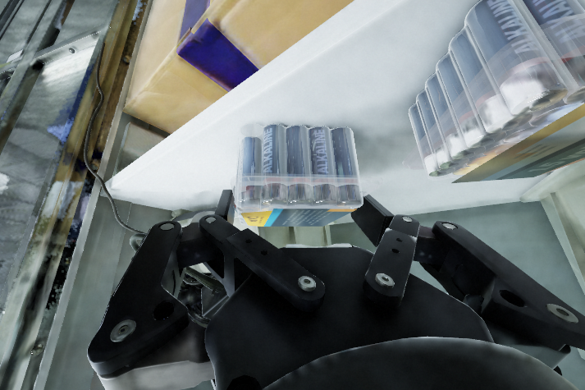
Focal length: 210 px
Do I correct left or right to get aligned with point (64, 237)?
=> Left
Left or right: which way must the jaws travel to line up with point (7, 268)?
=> Left
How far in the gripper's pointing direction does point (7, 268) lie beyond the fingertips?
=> Approx. 24 mm
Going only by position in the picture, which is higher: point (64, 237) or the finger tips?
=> The finger tips
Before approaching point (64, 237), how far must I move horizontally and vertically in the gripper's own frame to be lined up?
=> 224 mm to the left / 62 mm down
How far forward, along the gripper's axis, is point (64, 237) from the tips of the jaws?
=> Approx. 41 mm
